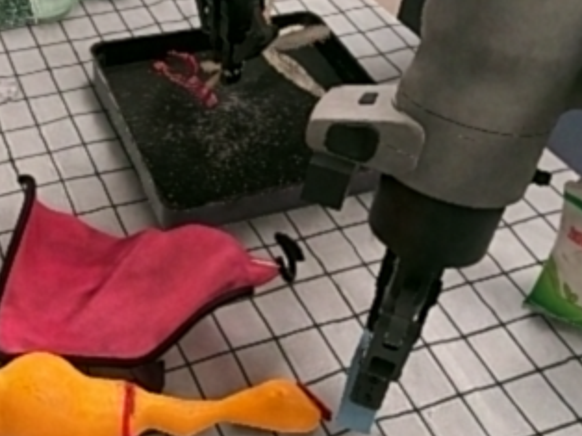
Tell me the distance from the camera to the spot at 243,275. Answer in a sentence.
The picture puts the spot at 243,275 at a depth of 24.9 inches.
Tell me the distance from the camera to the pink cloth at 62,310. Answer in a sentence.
The picture puts the pink cloth at 62,310 at a depth of 25.8 inches.
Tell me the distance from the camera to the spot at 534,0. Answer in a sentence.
The picture puts the spot at 534,0 at a depth of 17.1 inches.
